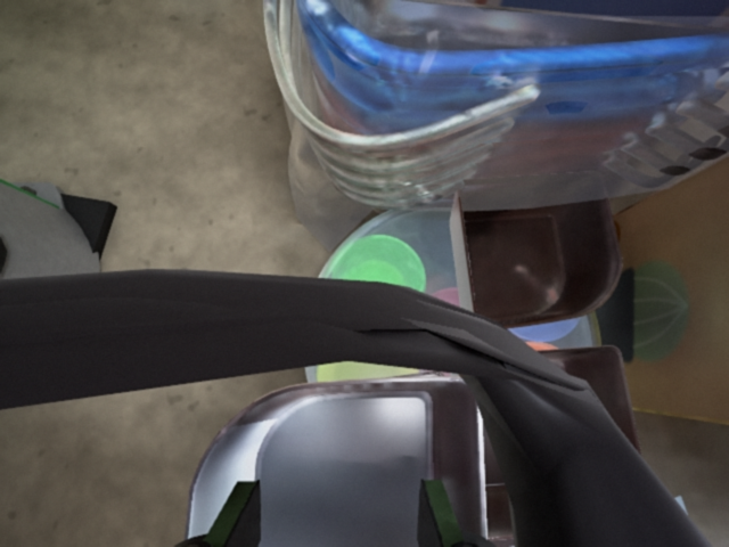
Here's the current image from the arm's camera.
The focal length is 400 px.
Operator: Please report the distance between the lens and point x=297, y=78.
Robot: 21.7 centimeters.
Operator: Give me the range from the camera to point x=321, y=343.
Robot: 2.7 centimeters.
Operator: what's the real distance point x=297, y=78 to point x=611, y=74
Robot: 14.8 centimeters.
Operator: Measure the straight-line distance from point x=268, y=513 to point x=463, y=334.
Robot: 18.9 centimeters.
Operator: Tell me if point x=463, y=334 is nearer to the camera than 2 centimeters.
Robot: No.
